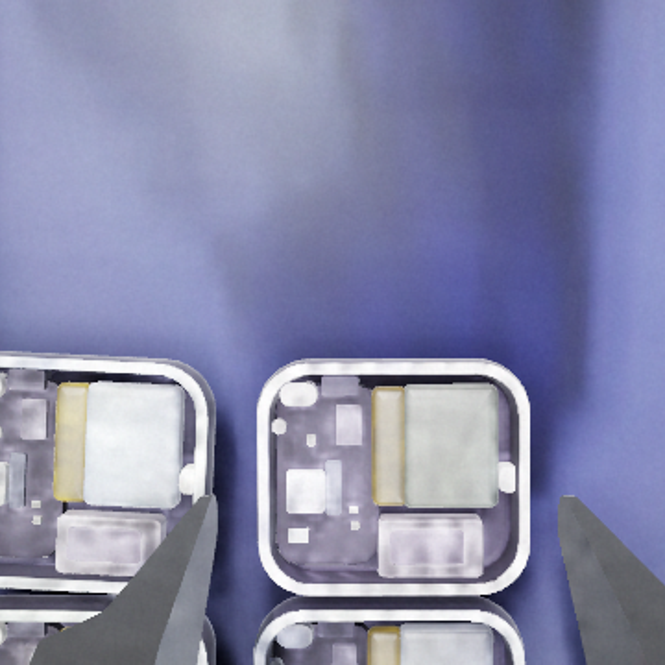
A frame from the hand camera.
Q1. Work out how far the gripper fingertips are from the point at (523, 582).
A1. 43 millimetres.

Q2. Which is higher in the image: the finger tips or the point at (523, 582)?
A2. The finger tips.

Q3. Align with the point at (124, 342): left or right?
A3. Left.

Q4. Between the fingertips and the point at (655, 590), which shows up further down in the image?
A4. The point at (655, 590).

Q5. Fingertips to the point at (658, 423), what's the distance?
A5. 57 millimetres.

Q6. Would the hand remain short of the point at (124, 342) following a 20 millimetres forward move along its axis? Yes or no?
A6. Yes.

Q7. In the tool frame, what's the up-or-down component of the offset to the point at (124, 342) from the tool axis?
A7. Up: 8 millimetres.

